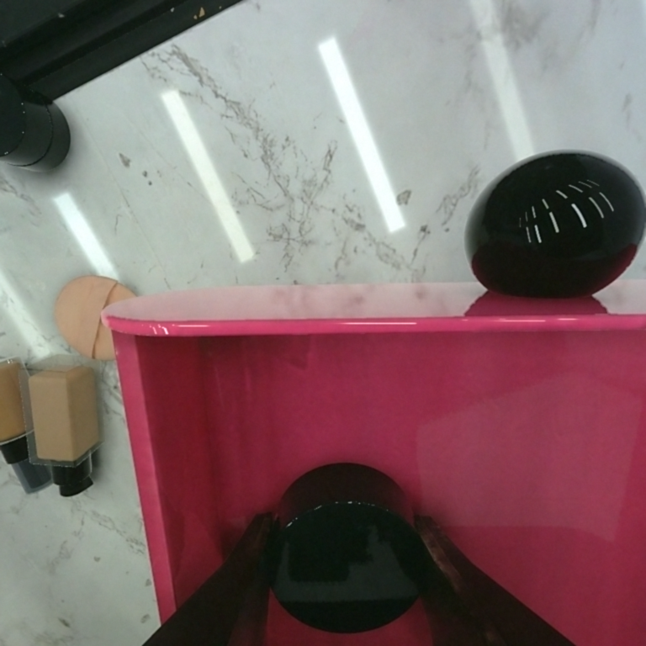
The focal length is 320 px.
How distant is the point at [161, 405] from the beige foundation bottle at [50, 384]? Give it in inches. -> roughly 7.8 in
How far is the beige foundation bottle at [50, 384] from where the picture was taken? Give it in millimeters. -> roughly 207 mm
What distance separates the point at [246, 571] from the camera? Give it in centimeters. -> roughly 7.5 cm
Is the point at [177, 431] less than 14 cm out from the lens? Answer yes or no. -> yes
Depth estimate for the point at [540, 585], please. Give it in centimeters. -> roughly 11.2 cm
